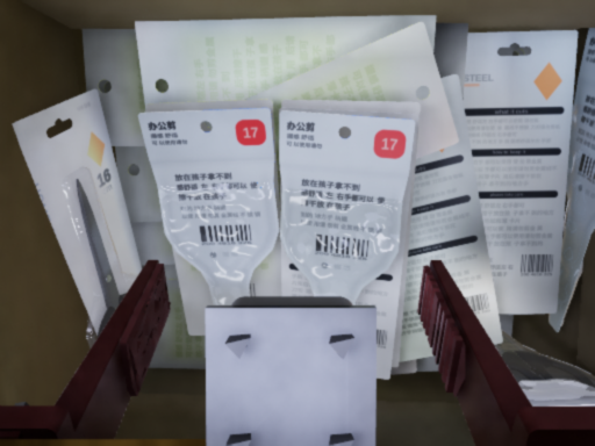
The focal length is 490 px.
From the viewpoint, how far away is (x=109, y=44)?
1.101 ft

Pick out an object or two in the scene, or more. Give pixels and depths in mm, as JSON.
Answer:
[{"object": "white card", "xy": [104, 265], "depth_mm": 336}]

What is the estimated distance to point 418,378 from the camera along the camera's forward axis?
1.414ft

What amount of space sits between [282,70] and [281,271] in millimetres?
144

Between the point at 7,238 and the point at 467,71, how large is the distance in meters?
0.32

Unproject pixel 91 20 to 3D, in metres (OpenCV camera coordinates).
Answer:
(-0.132, -0.130, 0.312)

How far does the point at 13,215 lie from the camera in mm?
256

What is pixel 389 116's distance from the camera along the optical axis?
11.87 inches

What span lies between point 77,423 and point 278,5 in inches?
9.80

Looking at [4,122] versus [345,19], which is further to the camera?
[345,19]

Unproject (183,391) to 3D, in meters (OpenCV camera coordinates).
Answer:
(-0.093, 0.137, 0.395)

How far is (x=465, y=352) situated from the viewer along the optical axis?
13.9 cm

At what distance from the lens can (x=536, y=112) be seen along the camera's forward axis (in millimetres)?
360

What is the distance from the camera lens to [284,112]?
0.31 m

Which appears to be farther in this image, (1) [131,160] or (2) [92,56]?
(1) [131,160]

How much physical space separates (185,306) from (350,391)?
0.33m

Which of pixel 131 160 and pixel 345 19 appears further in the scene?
pixel 131 160

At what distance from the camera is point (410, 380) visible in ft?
1.40
